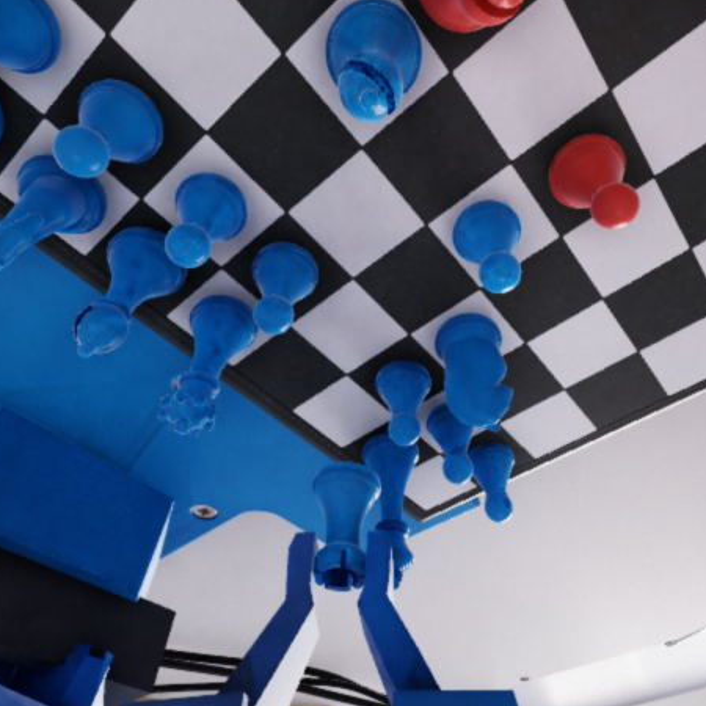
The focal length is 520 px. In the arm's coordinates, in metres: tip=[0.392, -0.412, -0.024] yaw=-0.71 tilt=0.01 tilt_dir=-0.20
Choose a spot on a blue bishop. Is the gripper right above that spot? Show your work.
Blue bishop: pixel (364, 47)
Going straight down, the gripper lands at: (385, 410)
Offset right in the image ≈ -0.003 m
Offset up in the image ≈ 0.095 m
Image right, in the arm's axes = (cos(yaw), sin(yaw)) = (cos(-0.71), sin(-0.71)) = (0.758, -0.652)
Image up, in the arm's axes = (-sin(yaw), cos(yaw)) = (0.652, 0.758)
Move = offset right * image right + offset up * image up = -0.003 * (0.758, -0.652) + 0.095 * (0.652, 0.758) = (0.060, 0.074) m
Target = tip + move = (0.392, -0.412) + (0.060, 0.074) = (0.452, -0.338) m
Length of the move = sqrt(0.060^2 + 0.074^2) = 0.095 m
Lined up (within 0.02 m)? 0.095 >= 0.02, so no
